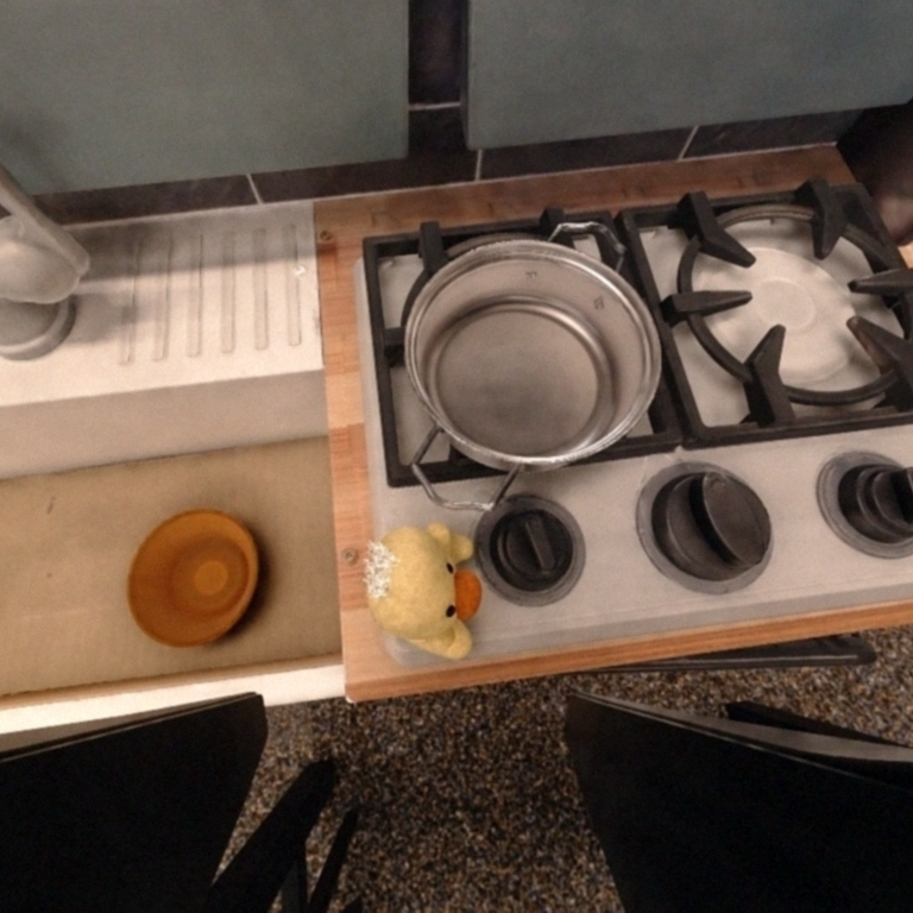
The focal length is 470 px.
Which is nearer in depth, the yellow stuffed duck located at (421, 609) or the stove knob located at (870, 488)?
The yellow stuffed duck

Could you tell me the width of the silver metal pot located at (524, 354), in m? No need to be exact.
About 0.10 meters

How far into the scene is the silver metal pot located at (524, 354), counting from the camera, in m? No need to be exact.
About 0.21 meters

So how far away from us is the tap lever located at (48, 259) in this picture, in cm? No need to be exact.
About 21 centimeters

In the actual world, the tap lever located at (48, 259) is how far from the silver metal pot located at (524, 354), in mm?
About 219 millimeters

